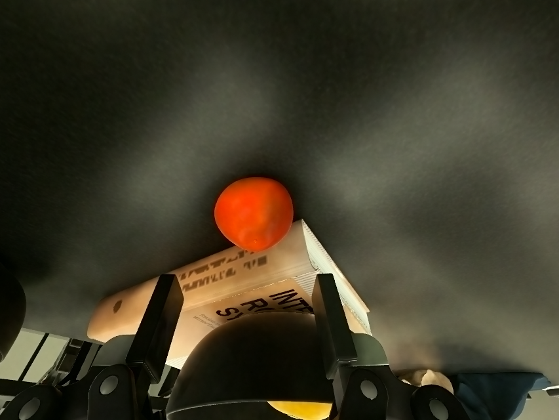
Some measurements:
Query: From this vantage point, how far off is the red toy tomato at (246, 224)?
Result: 13.2cm
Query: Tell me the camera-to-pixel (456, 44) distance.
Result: 11.5cm
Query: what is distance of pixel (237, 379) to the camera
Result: 13.3cm
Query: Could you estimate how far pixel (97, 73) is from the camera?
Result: 11.2cm
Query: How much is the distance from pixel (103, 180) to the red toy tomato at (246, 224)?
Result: 10.5cm
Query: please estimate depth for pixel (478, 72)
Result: 12.4cm
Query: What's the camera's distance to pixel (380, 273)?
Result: 24.7cm
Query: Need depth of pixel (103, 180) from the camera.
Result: 15.5cm
